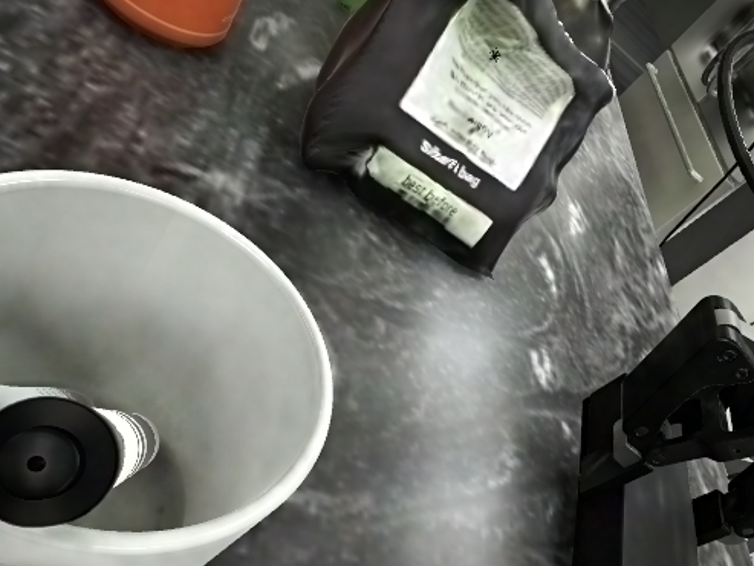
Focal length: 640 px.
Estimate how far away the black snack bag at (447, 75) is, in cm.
33.3
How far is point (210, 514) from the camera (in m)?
0.172
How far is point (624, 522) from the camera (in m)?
0.269
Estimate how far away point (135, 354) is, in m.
0.181
